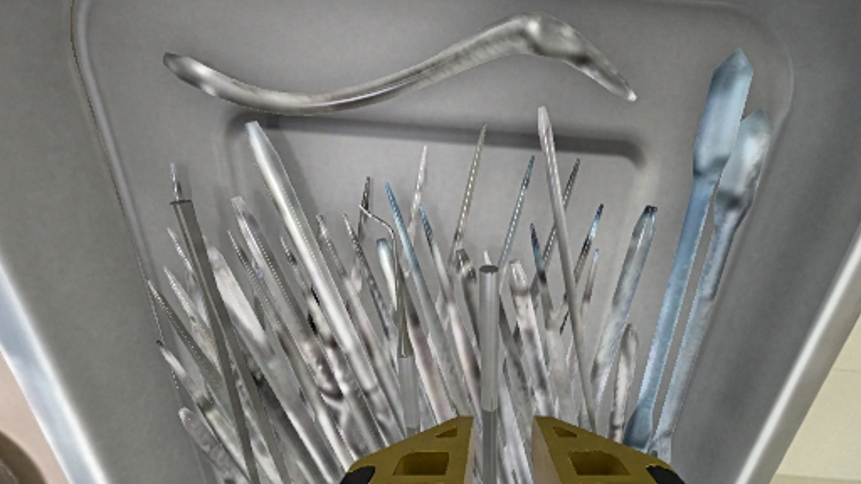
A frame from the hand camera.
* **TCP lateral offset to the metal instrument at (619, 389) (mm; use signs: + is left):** -40
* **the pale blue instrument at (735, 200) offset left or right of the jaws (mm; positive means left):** -61
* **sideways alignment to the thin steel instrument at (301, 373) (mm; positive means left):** +63
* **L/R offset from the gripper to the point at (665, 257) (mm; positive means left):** -49
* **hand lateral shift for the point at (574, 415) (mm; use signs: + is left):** -25
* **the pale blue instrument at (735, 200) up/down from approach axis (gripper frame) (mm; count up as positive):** +63
